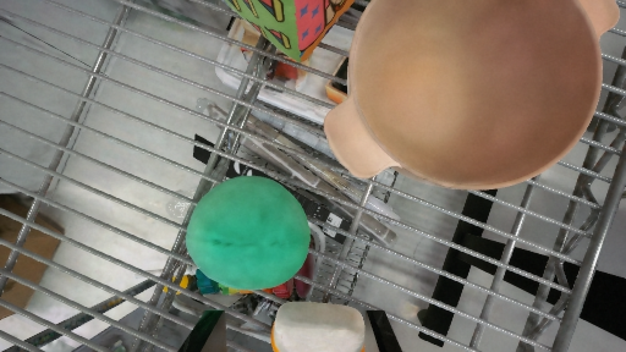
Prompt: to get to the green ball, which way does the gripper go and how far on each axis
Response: left by 1.9 cm, up by 3.6 cm, forward by 1.9 cm

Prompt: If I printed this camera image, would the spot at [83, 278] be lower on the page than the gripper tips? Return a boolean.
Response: false

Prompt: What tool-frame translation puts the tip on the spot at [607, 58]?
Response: right by 21.0 cm, up by 14.0 cm, forward by 7.7 cm

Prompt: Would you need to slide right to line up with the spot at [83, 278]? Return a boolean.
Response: false

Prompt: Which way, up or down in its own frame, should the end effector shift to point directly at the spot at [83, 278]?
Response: down

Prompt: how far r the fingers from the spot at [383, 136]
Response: 12.3 cm

